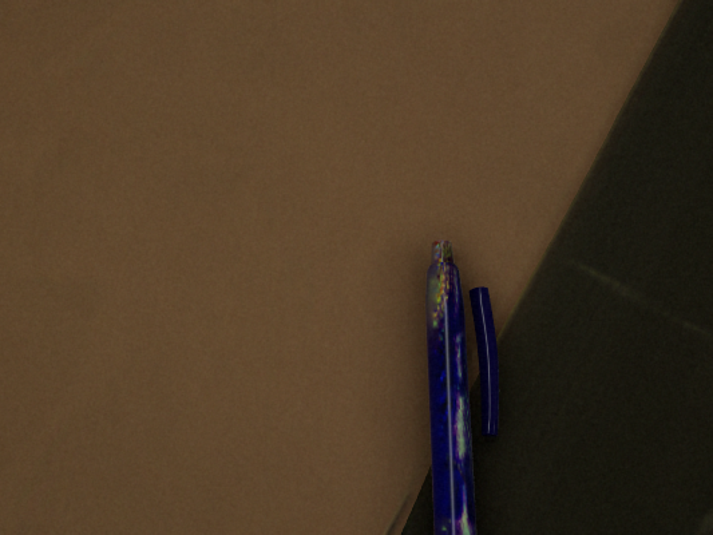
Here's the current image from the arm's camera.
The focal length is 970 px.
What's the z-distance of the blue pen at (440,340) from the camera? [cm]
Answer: Roughly 26.2 cm.
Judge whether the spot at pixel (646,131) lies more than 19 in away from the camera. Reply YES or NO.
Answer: NO.
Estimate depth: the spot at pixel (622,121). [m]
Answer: Around 0.294 m.
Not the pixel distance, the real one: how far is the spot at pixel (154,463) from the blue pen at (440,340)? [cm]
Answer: Straight line: 8.6 cm.
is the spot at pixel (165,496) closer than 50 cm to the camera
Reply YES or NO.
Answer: YES.
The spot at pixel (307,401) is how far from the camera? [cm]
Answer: Estimated at 27.1 cm.
